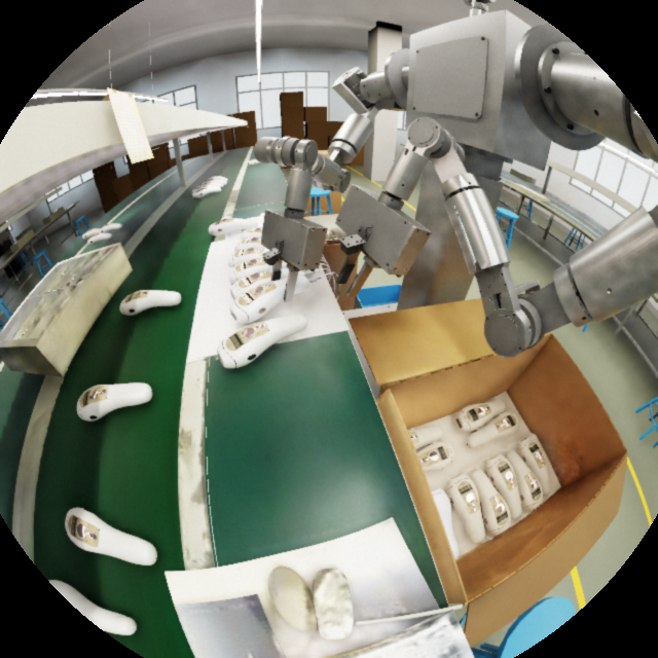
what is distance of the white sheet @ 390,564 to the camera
0.241 meters
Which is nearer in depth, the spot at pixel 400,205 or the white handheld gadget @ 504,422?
the spot at pixel 400,205
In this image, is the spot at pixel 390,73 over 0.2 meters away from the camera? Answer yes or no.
yes
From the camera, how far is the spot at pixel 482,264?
0.304 meters
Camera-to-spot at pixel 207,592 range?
0.196 meters
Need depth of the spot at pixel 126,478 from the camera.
0.301 meters
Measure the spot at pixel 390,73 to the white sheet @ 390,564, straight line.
1.005 meters
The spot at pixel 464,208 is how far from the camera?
0.301 meters
